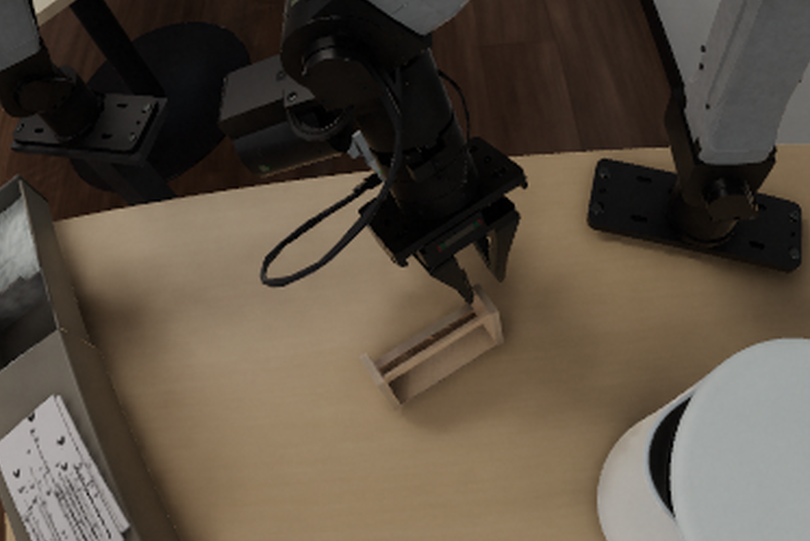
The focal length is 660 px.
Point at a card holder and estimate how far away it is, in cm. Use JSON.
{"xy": [483, 329], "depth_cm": 53.8}
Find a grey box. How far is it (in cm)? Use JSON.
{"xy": [16, 329], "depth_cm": 54.4}
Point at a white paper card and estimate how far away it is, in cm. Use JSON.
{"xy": [68, 522], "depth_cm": 42.0}
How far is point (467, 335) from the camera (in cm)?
53.7
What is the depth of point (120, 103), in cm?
61.6
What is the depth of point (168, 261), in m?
0.570
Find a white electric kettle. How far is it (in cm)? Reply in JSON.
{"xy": [726, 502], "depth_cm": 27.4}
